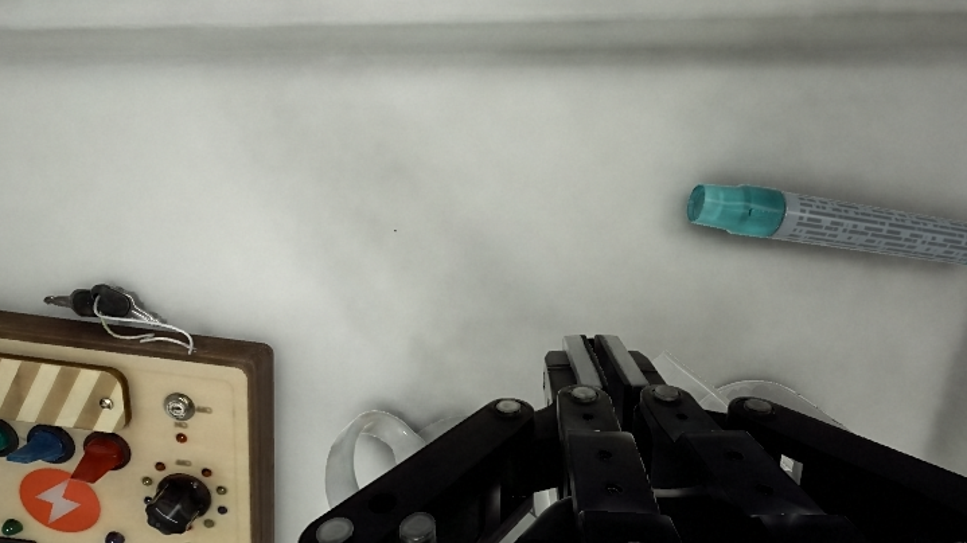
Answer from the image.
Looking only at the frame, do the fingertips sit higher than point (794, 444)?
Yep.
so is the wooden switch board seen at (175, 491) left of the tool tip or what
yep
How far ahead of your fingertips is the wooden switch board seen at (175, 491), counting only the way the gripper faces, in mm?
That'd be 51 mm.
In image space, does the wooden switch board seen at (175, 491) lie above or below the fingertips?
In the image, the wooden switch board seen at (175, 491) is below the fingertips.
